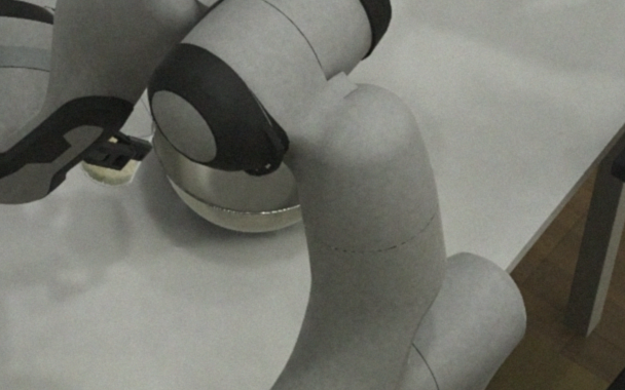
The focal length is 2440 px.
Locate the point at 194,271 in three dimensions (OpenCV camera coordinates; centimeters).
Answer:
(-12.5, 8.1, 258.0)

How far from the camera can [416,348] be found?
6.655ft

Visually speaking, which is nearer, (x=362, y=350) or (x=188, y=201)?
(x=362, y=350)

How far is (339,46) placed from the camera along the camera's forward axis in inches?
74.02

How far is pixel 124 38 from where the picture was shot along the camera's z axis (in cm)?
194.0

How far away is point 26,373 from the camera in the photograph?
8.205 ft

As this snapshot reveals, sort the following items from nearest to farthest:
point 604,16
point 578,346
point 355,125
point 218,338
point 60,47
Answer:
point 355,125, point 60,47, point 218,338, point 604,16, point 578,346

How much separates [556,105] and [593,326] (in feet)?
2.500

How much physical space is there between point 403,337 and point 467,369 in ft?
0.344

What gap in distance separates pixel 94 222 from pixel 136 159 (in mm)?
189

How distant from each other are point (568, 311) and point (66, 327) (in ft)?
3.472

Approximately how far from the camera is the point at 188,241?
2.601 metres

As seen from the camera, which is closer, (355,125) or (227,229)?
(355,125)

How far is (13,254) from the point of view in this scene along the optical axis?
258.4 centimetres

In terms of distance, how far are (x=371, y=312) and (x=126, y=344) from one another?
625 mm

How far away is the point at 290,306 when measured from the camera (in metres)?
2.559

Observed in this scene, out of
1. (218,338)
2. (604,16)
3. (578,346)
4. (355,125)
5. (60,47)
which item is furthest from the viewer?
(578,346)

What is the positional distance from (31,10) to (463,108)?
2.223ft

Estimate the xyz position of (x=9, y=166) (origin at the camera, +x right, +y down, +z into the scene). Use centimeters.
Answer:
(-26.6, -2.5, 213.5)

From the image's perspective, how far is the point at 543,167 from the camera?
2.673 meters

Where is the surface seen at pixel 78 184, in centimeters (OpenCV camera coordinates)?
(-25.3, -1.2, 263.9)

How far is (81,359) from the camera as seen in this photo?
251.2 centimetres

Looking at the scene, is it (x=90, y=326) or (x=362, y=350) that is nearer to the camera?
(x=362, y=350)
